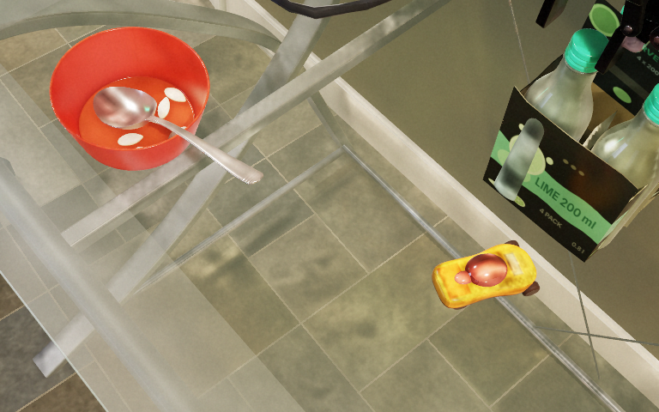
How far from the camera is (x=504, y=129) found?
0.600 metres

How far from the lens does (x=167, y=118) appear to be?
66.3 centimetres

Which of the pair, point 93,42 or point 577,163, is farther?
point 93,42

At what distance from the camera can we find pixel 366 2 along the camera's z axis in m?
0.349

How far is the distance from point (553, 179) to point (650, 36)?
151 mm

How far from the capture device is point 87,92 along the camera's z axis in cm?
66.2

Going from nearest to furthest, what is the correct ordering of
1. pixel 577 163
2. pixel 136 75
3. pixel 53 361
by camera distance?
pixel 577 163
pixel 136 75
pixel 53 361

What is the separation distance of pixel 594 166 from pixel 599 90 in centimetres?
6.7

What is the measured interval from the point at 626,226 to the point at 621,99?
0.397 ft

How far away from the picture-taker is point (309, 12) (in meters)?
0.354

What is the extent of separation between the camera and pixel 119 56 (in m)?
0.665

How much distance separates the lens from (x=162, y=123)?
0.611 meters

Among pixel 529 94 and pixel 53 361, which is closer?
pixel 529 94

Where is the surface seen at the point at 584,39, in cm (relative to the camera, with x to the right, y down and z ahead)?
(16.4, -10.7, 52.2)

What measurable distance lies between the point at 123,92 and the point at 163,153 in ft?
0.288

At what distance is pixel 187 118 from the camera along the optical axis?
2.182 ft

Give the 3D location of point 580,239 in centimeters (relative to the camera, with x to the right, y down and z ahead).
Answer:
(18.9, 2.6, 61.3)
